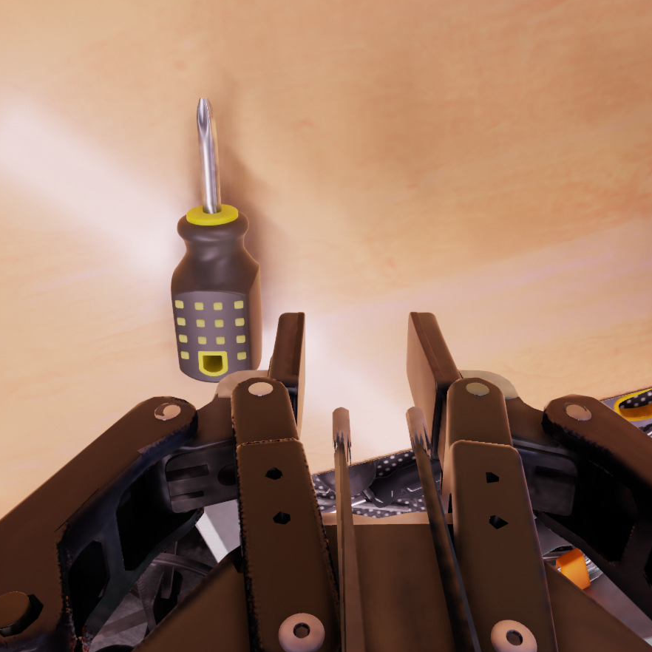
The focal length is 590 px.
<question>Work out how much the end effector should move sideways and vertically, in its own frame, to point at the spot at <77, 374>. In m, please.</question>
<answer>0.110 left, 0.050 down</answer>
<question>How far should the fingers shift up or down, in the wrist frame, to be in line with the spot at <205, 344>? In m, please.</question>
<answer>0.016 down</answer>
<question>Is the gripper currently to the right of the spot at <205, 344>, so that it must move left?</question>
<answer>Yep</answer>
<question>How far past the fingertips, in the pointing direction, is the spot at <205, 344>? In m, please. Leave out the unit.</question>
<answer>0.023</answer>
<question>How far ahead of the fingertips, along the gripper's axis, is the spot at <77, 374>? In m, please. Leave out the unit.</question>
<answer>0.055</answer>
